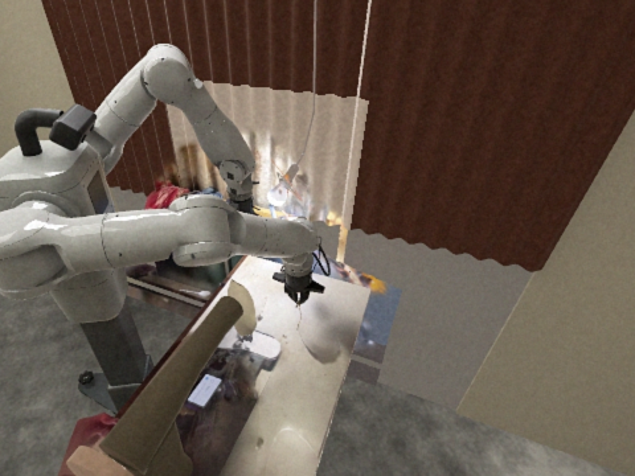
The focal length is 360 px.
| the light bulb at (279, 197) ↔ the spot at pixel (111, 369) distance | 72 centimeters |
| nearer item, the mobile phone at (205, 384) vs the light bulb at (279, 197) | The mobile phone |
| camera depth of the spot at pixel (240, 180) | 100 centimeters |
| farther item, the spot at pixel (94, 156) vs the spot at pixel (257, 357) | The spot at pixel (257, 357) |
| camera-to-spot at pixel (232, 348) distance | 102 centimeters |
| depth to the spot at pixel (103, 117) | 78 centimeters |
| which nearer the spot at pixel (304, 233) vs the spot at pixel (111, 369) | The spot at pixel (304, 233) |
